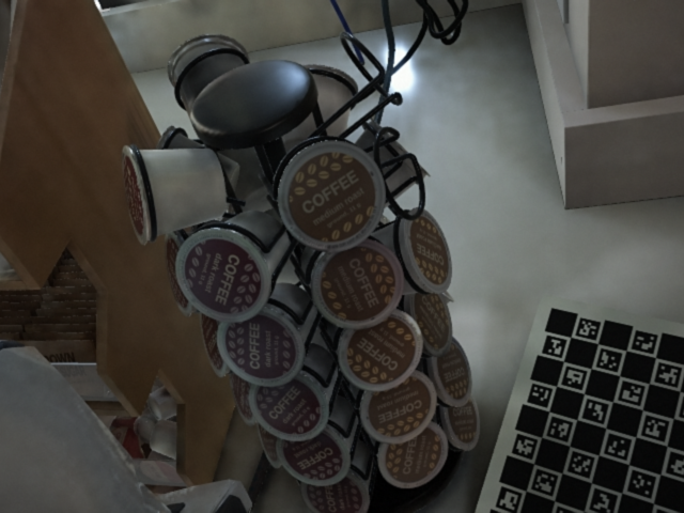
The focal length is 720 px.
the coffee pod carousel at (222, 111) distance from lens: 0.35 m
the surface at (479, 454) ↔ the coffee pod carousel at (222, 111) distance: 0.35 m
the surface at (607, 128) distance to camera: 0.65 m
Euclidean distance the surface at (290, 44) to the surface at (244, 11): 0.08 m
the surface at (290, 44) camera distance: 1.10 m
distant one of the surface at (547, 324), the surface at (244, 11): The surface at (244, 11)
